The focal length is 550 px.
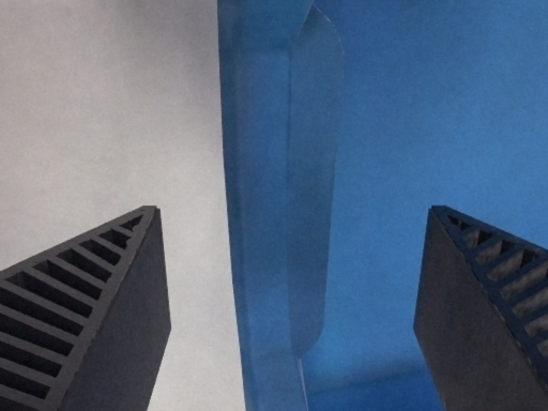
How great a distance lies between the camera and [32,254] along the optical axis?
0.556 feet

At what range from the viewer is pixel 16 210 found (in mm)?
160

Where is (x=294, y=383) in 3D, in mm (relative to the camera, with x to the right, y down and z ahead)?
(5, 39, 120)

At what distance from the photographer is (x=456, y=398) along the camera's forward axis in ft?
0.266

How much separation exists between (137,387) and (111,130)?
92 mm

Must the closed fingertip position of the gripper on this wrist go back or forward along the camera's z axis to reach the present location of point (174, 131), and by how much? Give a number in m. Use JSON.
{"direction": "forward", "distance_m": 0.057}

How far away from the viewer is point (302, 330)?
12.0cm

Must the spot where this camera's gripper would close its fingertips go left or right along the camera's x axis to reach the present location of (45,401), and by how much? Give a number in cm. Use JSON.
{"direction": "left", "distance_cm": 2.6}

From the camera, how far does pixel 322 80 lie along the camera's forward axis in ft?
0.294

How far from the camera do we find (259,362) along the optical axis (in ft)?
0.392

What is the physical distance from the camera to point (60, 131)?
0.497 ft

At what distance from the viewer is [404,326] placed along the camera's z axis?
230 millimetres

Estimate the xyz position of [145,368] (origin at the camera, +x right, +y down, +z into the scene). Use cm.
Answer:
(-2.0, 2.5, 8.5)

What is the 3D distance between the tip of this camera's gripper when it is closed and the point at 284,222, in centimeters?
0.8

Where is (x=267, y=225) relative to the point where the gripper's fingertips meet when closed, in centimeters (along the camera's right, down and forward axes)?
(-0.5, -0.7, -0.1)

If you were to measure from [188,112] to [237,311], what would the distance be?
0.067 m

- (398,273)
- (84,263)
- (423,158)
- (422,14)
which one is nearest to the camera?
(84,263)

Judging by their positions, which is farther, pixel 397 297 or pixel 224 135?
pixel 397 297

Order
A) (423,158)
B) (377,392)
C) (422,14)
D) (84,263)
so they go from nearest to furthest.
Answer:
1. (84,263)
2. (422,14)
3. (423,158)
4. (377,392)

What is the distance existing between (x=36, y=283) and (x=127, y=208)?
0.316 feet

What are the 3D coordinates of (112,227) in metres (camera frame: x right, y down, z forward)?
(-0.025, 0.003, 0.087)

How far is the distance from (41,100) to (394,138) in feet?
0.346

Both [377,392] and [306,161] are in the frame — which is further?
[377,392]

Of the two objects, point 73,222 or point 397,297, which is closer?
point 73,222

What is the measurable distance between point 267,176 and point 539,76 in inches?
5.01

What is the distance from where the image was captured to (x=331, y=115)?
93mm

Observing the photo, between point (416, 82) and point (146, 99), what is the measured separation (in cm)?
8.1
